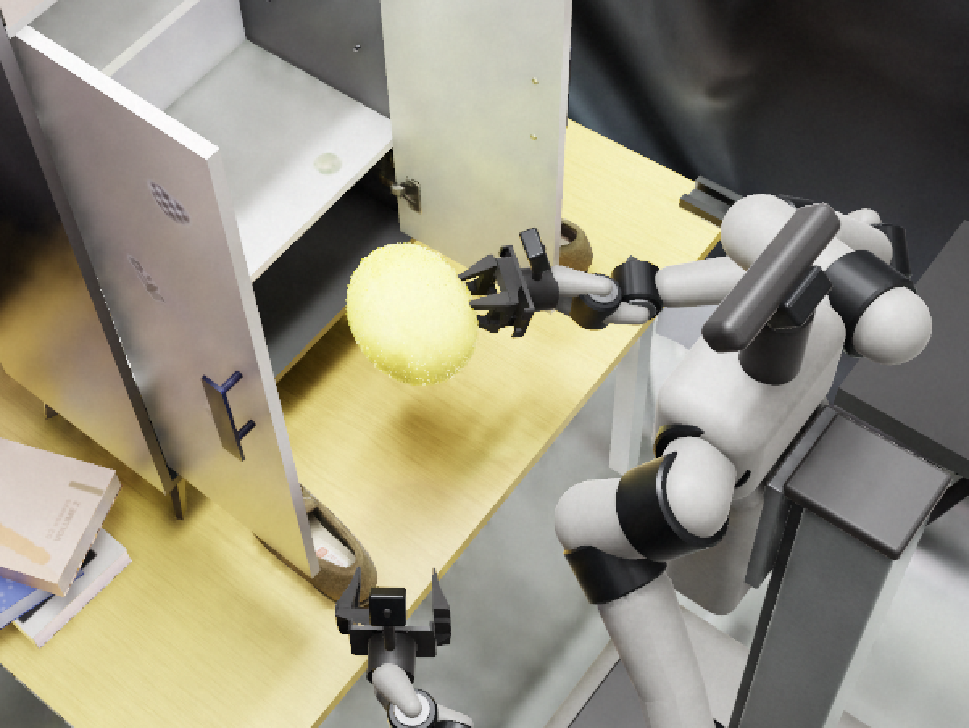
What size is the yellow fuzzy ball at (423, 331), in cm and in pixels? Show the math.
Real size: about 18.1 cm
Edges: (368, 255), (454, 374)
Size in the image = sqrt((454 - 368)^2 + (374 - 255)^2) = 147 px
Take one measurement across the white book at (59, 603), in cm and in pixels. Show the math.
Real size: about 17.1 cm
Edges: (27, 638), (118, 542)
Size in the image = sqrt((118 - 27)^2 + (638 - 542)^2) = 132 px
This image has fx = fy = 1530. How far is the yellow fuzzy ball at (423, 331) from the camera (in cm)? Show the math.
Depth = focal length * real size / size in the image = 1530 * 18.1 / 147 = 188.4 cm
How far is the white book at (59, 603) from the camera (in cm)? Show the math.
Depth = focal length * real size / size in the image = 1530 * 17.1 / 132 = 198.2 cm
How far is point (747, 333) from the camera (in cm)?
134.2
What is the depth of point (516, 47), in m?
1.73
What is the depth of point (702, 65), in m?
2.57
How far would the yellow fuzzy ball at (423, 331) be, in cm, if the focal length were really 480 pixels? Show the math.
Depth = focal length * real size / size in the image = 480 * 18.1 / 147 = 59.1 cm
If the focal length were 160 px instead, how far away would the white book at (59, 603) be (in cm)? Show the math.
Depth = focal length * real size / size in the image = 160 * 17.1 / 132 = 20.7 cm
